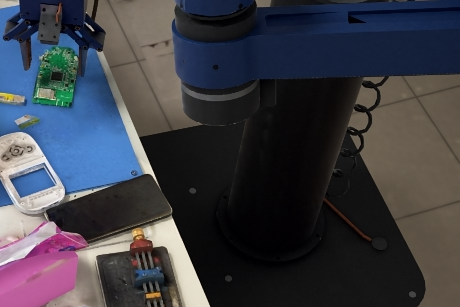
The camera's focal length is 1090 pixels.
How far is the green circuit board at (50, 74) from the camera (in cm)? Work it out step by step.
Real size ≈ 5.5 cm
Edge pixels: (37, 73), (76, 78)
Size in pixels = √((76 − 37)² + (78 − 73)²) = 39 px
Distance = focal length × real size ÷ size in pixels = 1090 × 5.5 ÷ 39 = 153.7 cm
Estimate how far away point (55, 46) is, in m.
1.56
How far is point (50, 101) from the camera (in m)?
1.50
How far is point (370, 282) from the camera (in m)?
1.90
